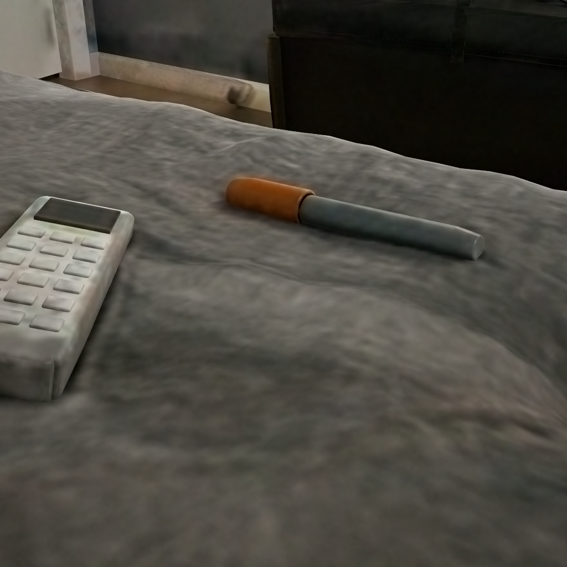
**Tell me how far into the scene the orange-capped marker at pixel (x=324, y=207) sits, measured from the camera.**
Close to 343 mm.

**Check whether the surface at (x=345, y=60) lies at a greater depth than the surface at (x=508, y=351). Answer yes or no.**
yes

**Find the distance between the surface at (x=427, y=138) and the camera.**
Estimated at 1468 mm.

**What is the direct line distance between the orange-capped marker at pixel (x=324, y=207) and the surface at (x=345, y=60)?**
The distance is about 1239 mm.

